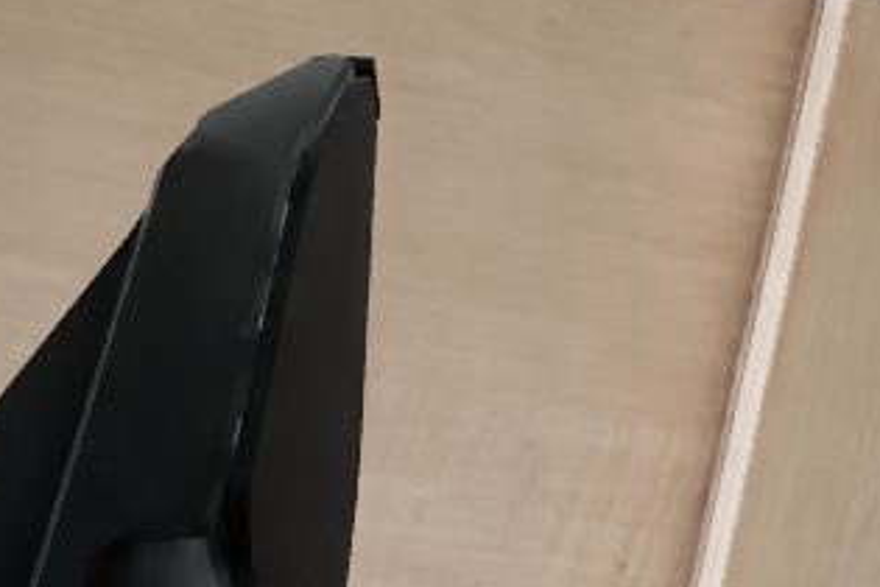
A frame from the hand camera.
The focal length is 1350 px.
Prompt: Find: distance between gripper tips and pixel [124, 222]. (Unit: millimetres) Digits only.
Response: 127

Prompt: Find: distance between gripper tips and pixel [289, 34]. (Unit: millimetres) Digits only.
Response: 115

